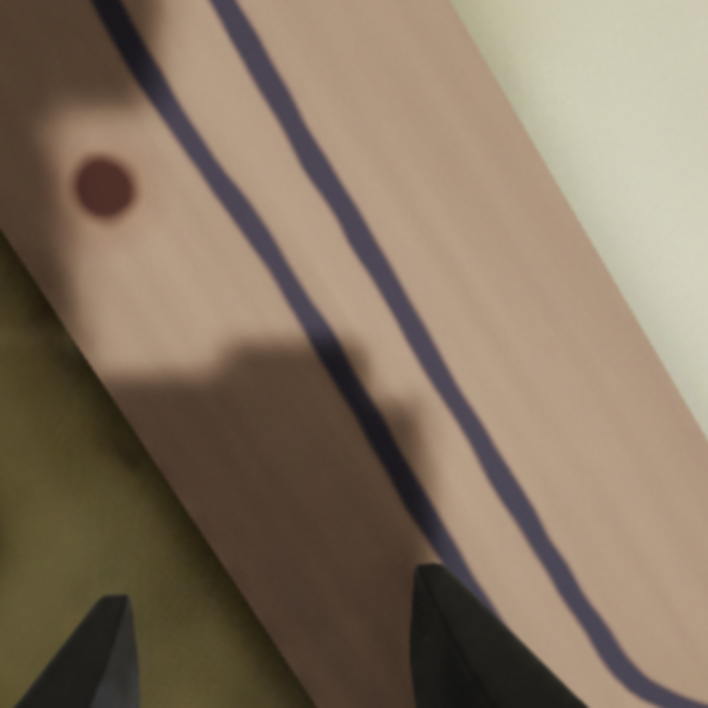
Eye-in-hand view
* **pixel (93,275) range from camera:** 14.2 centimeters
* **distance from camera to pixel (509,116):** 14.5 centimeters
* **pixel (413,548) depth from viewpoint:** 15.1 centimeters
* **depth at pixel (108,357):** 14.4 centimeters
* **pixel (668,241) vs pixel (438,571) depth delta:** 6.4 centimeters
